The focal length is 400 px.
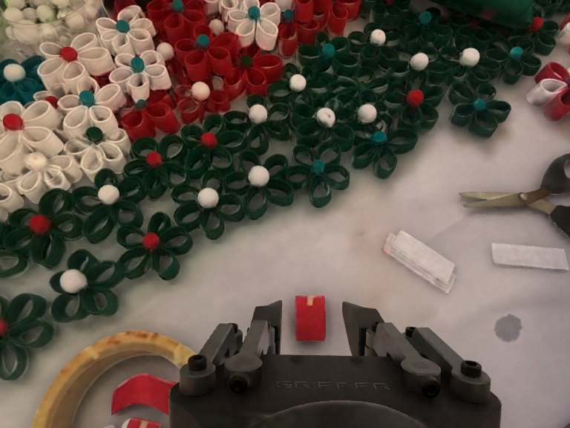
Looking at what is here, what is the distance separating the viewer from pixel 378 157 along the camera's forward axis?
278 millimetres

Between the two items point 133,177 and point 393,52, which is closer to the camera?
point 133,177

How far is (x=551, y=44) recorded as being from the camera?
1.084 ft

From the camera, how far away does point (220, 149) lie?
281 mm

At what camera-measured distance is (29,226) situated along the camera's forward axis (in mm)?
247

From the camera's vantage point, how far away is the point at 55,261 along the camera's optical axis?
0.247m

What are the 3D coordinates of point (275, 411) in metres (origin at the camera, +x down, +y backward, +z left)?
(0.051, -0.103, 0.002)

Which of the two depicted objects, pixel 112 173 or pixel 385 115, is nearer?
pixel 112 173

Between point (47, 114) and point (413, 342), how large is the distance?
0.264m

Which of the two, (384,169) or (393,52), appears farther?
(393,52)

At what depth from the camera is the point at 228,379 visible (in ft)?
0.371

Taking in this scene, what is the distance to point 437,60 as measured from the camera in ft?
1.056

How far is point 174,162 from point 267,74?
103mm

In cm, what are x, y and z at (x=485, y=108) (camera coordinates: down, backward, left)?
(-7.8, -29.5, -14.9)

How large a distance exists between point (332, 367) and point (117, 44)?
29.0 centimetres

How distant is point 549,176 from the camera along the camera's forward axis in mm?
271

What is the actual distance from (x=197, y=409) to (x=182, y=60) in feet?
0.880
